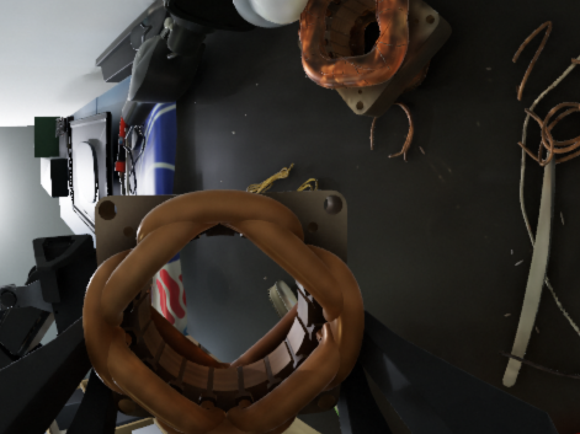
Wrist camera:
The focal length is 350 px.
* **the spot at pixel 406,344 observed depth:** 75 mm
* **the spot at pixel 60,25 camera distance:** 552 mm
* **depth of the spot at pixel 395,81:** 182 mm
* **est. distance the copper wound motor stator at 294,374 to the spot at pixel 406,344:** 27 mm
* **the spot at pixel 112,422-the spot at pixel 250,353 closer to camera:** The spot at pixel 112,422
* **the copper wound motor stator at 294,374 camera range:** 81 mm
